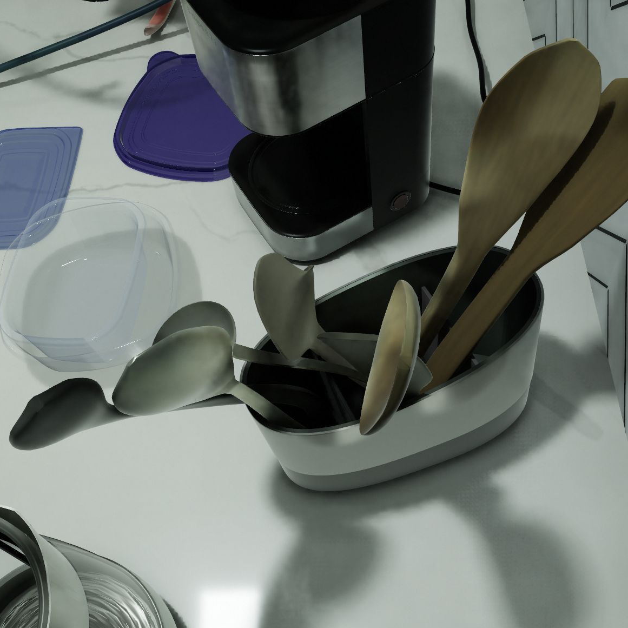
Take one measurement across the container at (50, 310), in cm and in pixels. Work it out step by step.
Physical size: about 11.6 cm
Edges: (12, 259), (142, 292)
Apparent size = sqrt((142 - 12)^2 + (292 - 259)^2) = 134 px
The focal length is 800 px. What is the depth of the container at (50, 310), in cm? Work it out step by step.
Distance from the camera = focal length * physical size / apparent size = 800 * 11.6 / 134 = 69.3 cm
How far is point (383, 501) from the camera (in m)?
0.633
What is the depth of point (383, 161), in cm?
68.0
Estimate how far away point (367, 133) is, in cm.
64.3
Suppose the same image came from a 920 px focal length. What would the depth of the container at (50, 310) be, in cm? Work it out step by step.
Distance from the camera = focal length * physical size / apparent size = 920 * 11.6 / 134 = 79.6 cm
